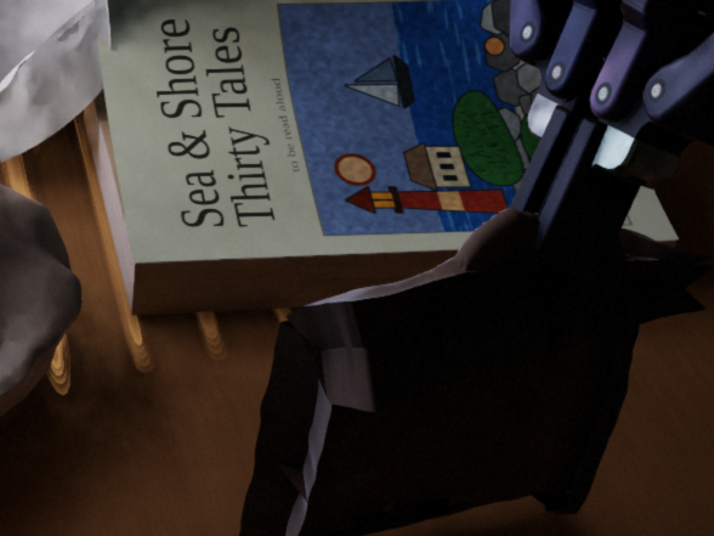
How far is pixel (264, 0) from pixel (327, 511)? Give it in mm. Approx. 253 mm.
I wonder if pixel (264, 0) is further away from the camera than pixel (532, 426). Yes.
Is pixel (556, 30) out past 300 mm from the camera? Yes.
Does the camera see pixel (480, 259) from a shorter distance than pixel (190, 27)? Yes.
